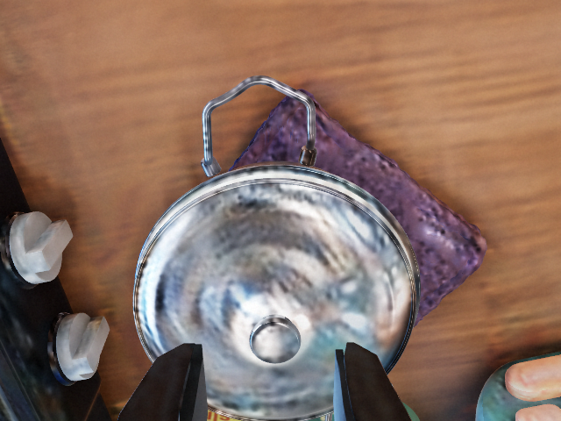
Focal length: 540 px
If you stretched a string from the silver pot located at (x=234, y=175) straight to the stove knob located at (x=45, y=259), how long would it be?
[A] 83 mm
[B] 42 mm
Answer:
A
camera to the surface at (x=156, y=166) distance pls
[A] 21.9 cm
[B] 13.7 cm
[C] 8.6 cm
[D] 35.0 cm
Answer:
A
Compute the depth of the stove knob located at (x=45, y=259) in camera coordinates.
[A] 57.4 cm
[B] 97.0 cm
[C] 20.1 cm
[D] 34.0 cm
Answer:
C
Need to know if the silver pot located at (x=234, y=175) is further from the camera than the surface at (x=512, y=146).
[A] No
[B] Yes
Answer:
A
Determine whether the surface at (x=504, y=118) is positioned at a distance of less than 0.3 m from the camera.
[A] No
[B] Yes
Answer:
B
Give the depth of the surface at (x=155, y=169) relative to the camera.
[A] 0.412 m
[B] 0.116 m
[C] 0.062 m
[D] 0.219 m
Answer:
D
